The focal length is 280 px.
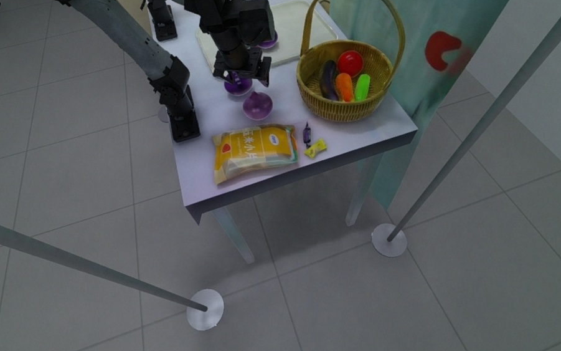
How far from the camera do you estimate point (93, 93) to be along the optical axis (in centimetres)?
197.9

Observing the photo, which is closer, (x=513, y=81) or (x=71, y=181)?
(x=513, y=81)

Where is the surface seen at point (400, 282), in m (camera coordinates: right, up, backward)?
(0.523, -0.461, -1.225)

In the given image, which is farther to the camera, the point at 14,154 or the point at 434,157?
the point at 14,154

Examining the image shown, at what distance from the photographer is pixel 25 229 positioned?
1486 millimetres

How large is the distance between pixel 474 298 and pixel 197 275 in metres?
1.196

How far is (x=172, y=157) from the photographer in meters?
1.654

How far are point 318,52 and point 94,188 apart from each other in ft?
4.679

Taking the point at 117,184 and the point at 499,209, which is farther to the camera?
the point at 117,184

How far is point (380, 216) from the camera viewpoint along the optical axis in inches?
54.40

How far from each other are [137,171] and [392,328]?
4.877ft

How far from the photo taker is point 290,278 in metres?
1.268

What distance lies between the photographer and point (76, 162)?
168.4cm

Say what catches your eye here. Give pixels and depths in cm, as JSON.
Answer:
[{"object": "red toy tomato", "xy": [347, 60], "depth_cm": 77.6}, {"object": "yellow food bag", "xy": [254, 145], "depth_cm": 67.8}, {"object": "dark purple eggplant", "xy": [327, 87], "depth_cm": 75.2}]

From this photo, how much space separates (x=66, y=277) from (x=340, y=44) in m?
1.527

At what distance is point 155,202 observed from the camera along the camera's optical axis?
1510mm

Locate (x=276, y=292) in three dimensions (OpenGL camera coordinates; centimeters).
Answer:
(-1.4, -50.8, -124.2)

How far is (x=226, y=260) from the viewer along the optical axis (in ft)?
4.358
